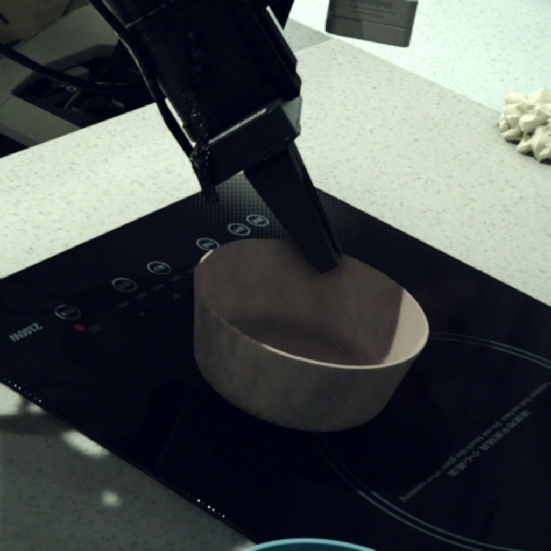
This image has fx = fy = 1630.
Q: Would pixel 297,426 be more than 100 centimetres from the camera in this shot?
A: No
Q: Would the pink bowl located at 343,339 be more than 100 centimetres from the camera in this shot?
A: No
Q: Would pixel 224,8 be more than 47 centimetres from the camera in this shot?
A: Yes
